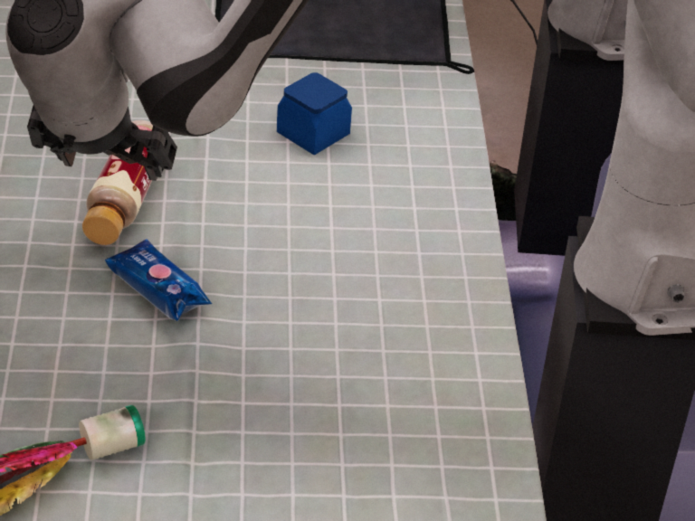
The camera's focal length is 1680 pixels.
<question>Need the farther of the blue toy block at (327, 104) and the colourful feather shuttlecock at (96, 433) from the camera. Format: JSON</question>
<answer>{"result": "blue toy block"}</answer>
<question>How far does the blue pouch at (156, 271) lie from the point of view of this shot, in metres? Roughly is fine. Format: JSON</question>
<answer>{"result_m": 1.7}</answer>
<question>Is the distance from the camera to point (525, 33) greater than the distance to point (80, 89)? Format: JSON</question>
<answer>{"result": true}</answer>
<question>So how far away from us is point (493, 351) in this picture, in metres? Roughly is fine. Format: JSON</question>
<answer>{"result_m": 1.7}</answer>
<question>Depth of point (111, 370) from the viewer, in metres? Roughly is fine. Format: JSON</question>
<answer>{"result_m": 1.7}</answer>
